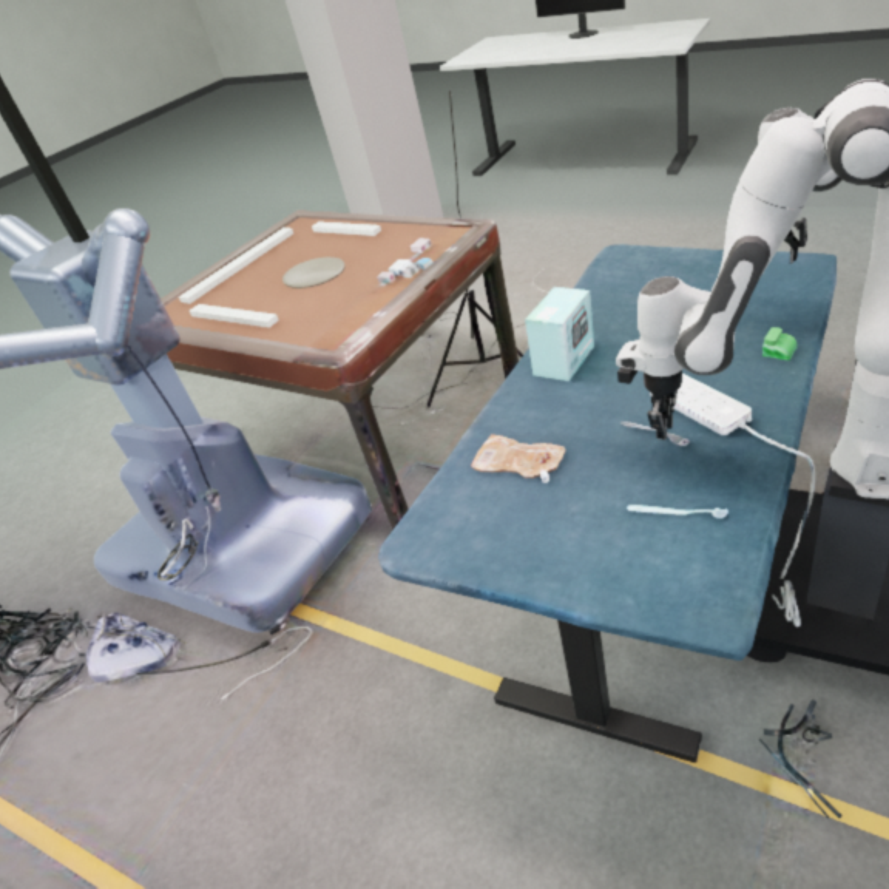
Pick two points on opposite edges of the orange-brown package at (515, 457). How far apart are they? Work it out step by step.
Actual size ≈ 18.6 cm
Endpoints: (478, 452), (558, 463)
Size in the image = √((558 - 478)² + (463 - 452)²) = 81 px
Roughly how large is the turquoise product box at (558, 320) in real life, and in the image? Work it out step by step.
Actual size ≈ 24.4 cm
Endpoints: (556, 287), (563, 379)
Size in the image = √((563 - 556)² + (379 - 287)²) = 92 px
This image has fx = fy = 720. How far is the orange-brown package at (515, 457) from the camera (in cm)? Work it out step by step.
Distance from the camera = focal length · actual size / size in the image = 720 · 18.6 / 81 = 165.3 cm
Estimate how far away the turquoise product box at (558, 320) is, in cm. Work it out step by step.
Distance from the camera = focal length · actual size / size in the image = 720 · 24.4 / 92 = 191.0 cm
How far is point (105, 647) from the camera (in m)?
2.26
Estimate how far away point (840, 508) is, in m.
1.45
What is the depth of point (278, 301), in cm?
240.1
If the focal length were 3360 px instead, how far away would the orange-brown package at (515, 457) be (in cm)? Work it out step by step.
Distance from the camera = focal length · actual size / size in the image = 3360 · 18.6 / 81 = 771.6 cm
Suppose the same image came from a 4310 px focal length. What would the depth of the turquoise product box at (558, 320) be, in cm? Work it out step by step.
Distance from the camera = focal length · actual size / size in the image = 4310 · 24.4 / 92 = 1143.1 cm
